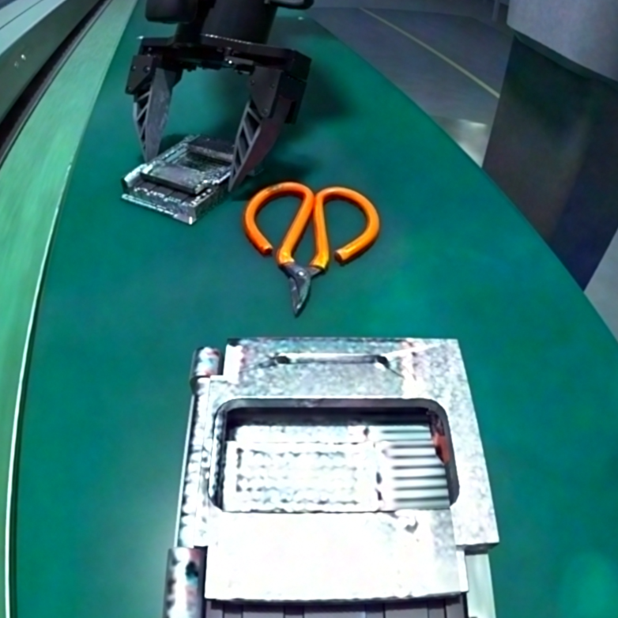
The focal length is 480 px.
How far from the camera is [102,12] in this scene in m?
0.983

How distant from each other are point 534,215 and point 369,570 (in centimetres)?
36.3

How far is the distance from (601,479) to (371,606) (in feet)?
0.546

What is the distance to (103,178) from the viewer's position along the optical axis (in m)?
0.362

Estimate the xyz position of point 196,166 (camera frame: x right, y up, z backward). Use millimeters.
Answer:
(-85, 112, -351)

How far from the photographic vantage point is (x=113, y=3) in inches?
42.56

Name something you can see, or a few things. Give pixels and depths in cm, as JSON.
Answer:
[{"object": "orange handled scissors", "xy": [321, 261], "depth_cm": 27.9}]

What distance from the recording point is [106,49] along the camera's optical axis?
68.1 centimetres

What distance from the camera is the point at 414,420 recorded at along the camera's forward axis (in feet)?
0.416

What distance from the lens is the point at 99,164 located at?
0.380 meters

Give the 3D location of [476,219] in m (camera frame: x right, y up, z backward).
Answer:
(0.121, 0.067, -0.329)

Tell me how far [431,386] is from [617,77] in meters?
0.285

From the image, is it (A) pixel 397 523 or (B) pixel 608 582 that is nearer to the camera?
(A) pixel 397 523

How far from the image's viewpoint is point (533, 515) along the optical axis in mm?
181

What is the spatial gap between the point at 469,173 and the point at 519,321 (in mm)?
167

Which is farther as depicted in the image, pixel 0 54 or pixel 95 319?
pixel 0 54

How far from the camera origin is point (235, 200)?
0.333 m
